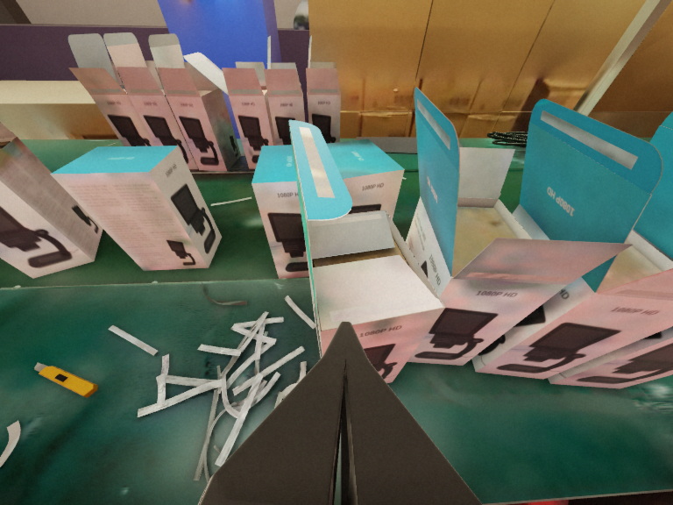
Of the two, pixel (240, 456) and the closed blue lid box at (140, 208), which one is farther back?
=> The closed blue lid box at (140, 208) lies farther out.
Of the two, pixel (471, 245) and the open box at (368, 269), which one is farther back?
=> Pixel (471, 245) lies farther out.
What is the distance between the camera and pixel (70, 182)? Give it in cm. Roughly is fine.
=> That's 35 cm.
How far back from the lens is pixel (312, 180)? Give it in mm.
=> Roughly 121 mm from the viewpoint.
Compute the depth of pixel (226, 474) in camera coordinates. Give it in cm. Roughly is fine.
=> Approximately 4 cm.
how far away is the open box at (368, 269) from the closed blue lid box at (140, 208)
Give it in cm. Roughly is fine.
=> 43 cm or so.
